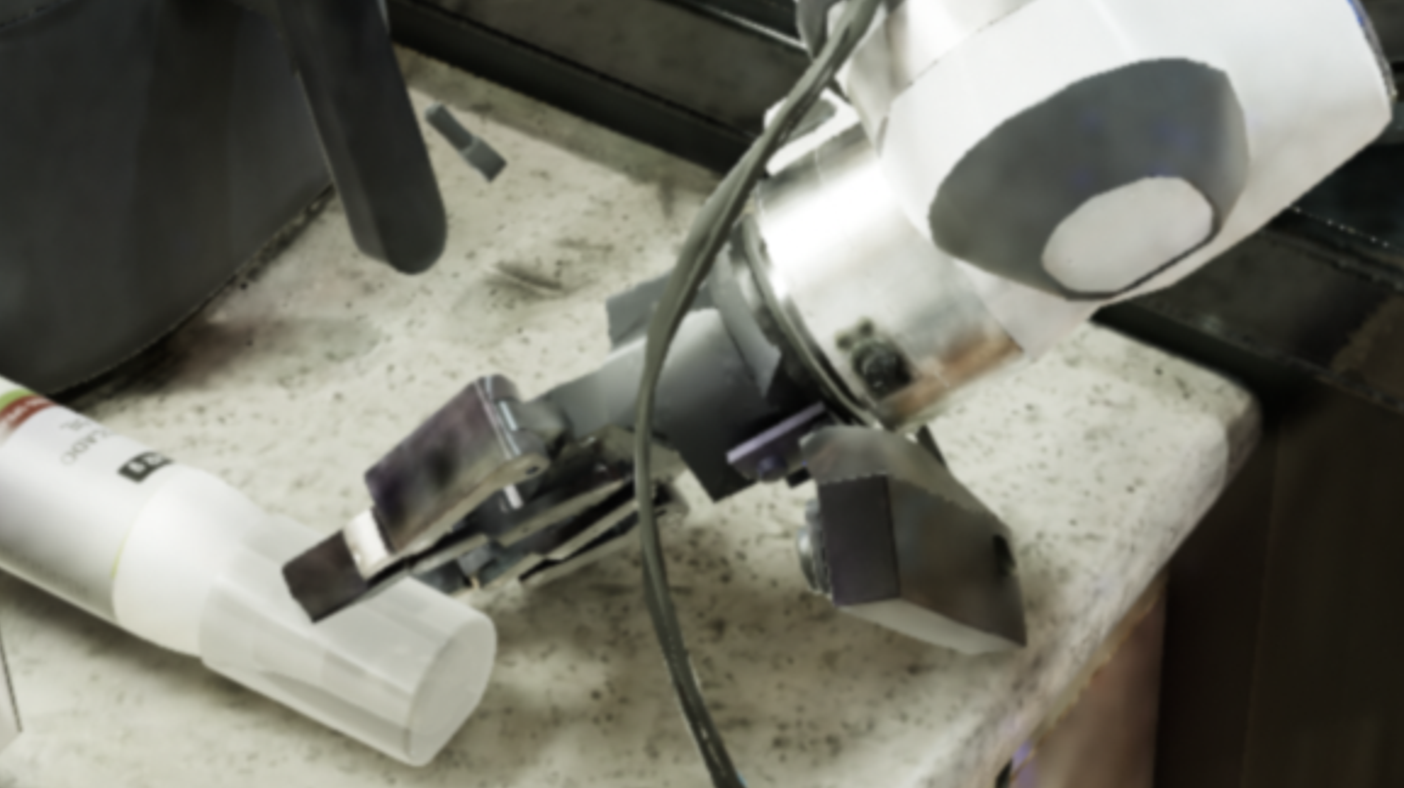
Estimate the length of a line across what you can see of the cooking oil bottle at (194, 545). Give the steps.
Actual size ≈ 5.3 cm
Edge pixels: (147, 639), (226, 483)
Size in the image = sqrt((226 - 147)^2 + (639 - 483)^2) = 175 px
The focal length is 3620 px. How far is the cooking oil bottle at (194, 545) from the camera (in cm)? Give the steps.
Distance from the camera = focal length * actual size / size in the image = 3620 * 5.3 / 175 = 109.6 cm
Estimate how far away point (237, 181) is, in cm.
123.2
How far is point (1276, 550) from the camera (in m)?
1.254
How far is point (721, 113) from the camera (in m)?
1.296
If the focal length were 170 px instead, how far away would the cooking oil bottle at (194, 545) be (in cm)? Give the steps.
Distance from the camera = focal length * actual size / size in the image = 170 * 5.3 / 175 = 5.1 cm
